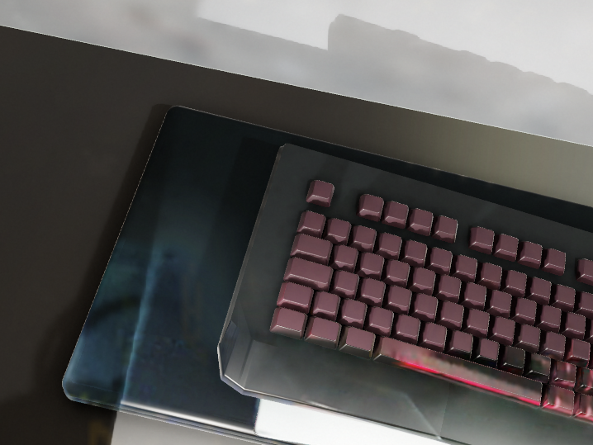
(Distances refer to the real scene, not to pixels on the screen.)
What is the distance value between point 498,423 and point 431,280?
107mm

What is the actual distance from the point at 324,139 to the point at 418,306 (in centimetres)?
20.2

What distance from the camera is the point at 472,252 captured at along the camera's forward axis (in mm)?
675

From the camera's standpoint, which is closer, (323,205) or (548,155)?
(323,205)

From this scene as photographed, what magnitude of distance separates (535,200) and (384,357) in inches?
8.36

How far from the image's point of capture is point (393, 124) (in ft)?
2.610

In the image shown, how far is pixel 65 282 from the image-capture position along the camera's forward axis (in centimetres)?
70.5

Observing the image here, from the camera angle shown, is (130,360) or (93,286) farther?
(93,286)

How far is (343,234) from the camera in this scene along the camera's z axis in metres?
0.654

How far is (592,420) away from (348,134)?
0.310 metres

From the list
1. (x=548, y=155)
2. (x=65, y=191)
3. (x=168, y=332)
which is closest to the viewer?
(x=168, y=332)

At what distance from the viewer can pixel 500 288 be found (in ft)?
2.182

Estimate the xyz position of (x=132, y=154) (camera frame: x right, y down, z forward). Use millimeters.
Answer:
(-133, -56, 761)

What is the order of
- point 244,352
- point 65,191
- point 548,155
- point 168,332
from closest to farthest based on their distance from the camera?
point 244,352 < point 168,332 < point 65,191 < point 548,155

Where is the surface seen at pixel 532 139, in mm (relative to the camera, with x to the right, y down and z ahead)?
(210, -74, 800)

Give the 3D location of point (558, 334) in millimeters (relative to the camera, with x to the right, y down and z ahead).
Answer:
(187, 81, 648)

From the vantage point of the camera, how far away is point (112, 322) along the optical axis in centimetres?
66.7

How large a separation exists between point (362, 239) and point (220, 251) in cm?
11.3

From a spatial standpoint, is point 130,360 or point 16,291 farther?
point 16,291

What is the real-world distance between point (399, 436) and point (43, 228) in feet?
1.023

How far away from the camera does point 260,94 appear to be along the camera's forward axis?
79.9 cm

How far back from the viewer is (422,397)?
0.623 m

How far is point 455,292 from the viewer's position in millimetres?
648
